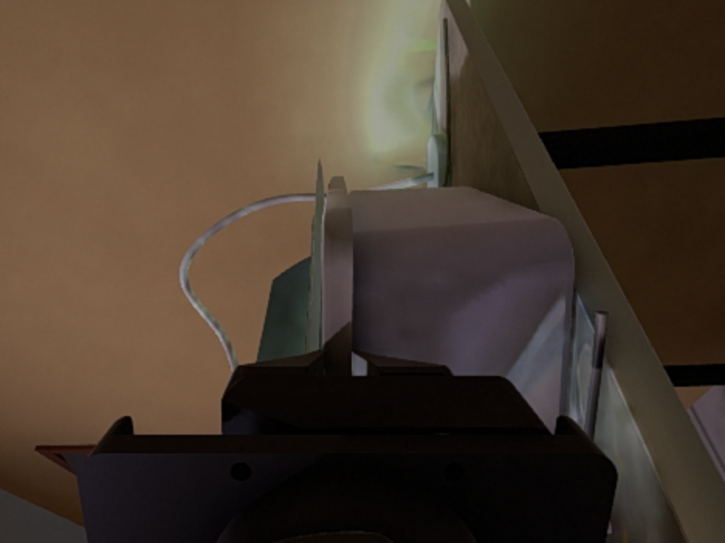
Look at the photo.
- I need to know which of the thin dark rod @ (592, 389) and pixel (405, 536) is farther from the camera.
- the thin dark rod @ (592, 389)
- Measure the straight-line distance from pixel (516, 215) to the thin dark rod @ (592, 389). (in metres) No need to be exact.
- approx. 0.09 metres
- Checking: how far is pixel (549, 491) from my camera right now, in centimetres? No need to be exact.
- approx. 9 centimetres
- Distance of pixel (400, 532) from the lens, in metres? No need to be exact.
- approx. 0.07 metres
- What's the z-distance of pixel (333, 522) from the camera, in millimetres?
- approx. 73 millimetres
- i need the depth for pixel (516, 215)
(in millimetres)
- approx. 229 millimetres
